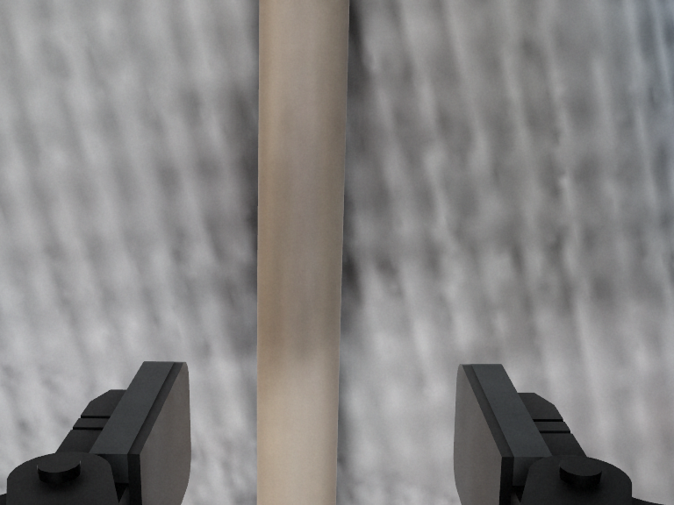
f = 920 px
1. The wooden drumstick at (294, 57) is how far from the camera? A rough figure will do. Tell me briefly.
15 cm.
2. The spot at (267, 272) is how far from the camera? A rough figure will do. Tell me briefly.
16 cm.
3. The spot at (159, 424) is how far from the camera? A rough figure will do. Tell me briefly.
13 cm.
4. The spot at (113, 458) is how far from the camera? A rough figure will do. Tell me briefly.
12 cm.
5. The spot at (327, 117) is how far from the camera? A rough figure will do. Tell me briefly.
16 cm.
